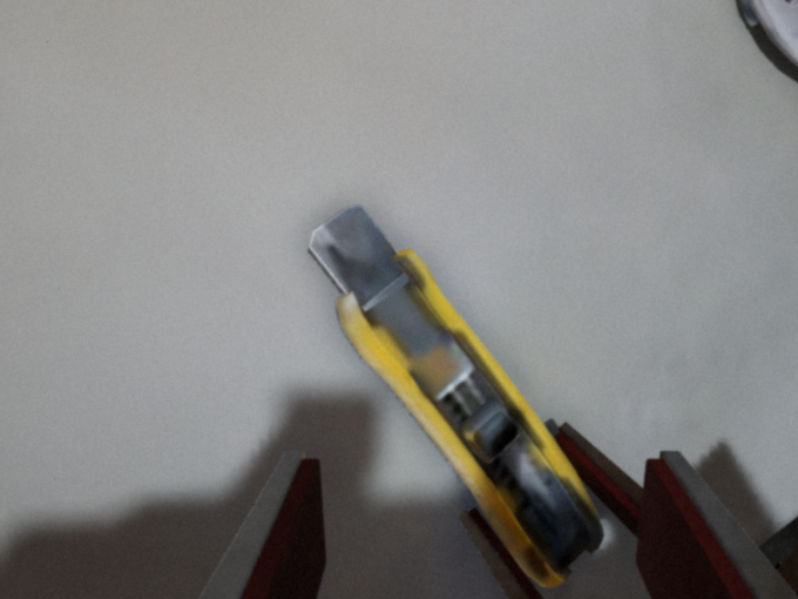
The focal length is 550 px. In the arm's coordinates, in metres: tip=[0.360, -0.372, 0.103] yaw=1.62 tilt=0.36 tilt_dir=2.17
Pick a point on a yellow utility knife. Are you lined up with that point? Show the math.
Yellow utility knife: pixel (474, 435)
Going straight down, the gripper lands at: (385, 383)
Gap right in the image ≈ 0.025 m
Gap up in the image ≈ -0.013 m
Image right, in the arm's axes = (cos(yaw), sin(yaw)) = (cos(1.62), sin(1.62)) = (-0.049, 0.999)
Image up, in the arm's axes = (-sin(yaw), cos(yaw)) = (-0.999, -0.049)
Move = gap right · image right + gap up · image up = 0.025 · (-0.049, 0.999) + (-0.013) · (-0.999, -0.049) = (0.012, 0.026) m
Goal = tip + move = (0.360, -0.372) + (0.012, 0.026) = (0.372, -0.346) m
Length of the move = √(0.012² + 0.026²) = 0.029 m
Lined up (within 0.02 m)? 0.029 ≥ 0.02, so no
